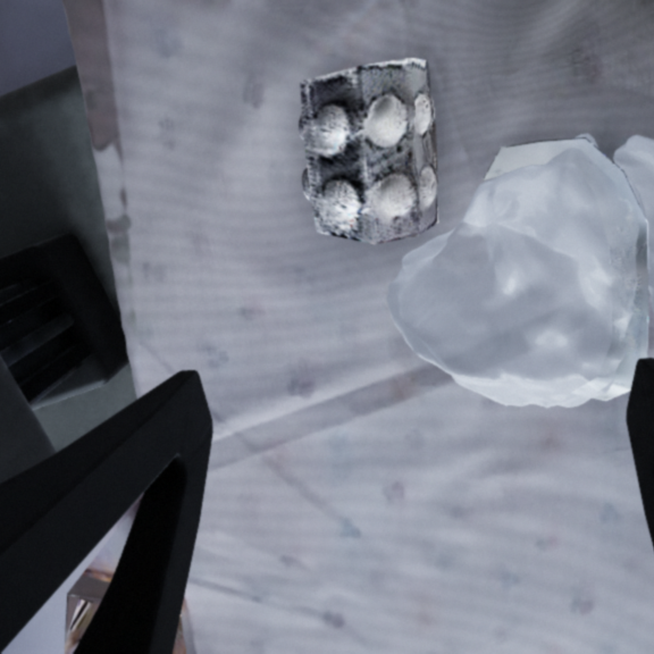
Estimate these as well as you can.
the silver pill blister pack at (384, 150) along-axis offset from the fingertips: 2.6 inches
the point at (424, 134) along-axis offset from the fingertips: 3.1 inches
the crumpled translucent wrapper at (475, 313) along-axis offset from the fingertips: 2.6 inches
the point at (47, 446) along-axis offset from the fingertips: 8.0 inches
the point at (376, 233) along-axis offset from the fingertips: 2.4 inches
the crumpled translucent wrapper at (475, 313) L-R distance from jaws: 0.7 inches to the right
